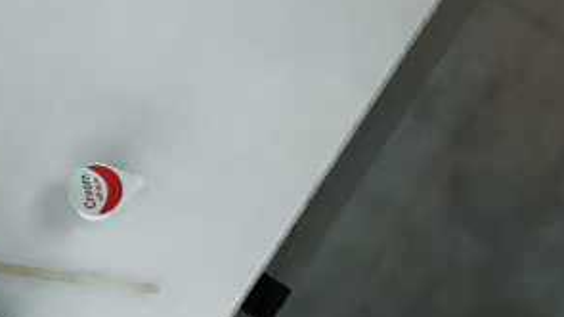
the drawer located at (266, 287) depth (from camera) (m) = 1.73
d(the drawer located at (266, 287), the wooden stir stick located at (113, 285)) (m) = 0.16
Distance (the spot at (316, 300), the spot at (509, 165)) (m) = 0.24
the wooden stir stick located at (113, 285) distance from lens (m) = 1.60
